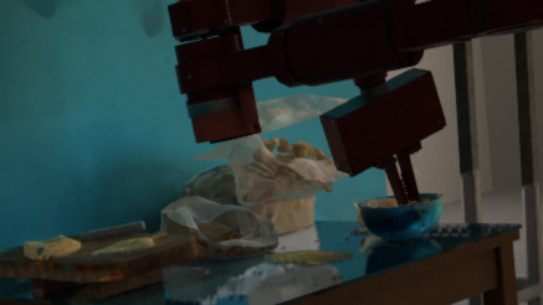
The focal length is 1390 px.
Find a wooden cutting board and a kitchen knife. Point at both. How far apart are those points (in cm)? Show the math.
Wooden cutting board: at (124, 269), depth ≈ 166.1 cm
Kitchen knife: at (117, 228), depth ≈ 185.0 cm
Difference across the image ≈ 5.1 cm
Depth difference = 185.0 − 166.1 = 18.9 cm
Total distance = √(difference across the image² + depth difference²) = √(5.1² + 18.9²) = 19.6 cm
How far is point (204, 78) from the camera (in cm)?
148.9
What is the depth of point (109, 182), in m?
2.089
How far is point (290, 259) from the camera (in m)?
1.846
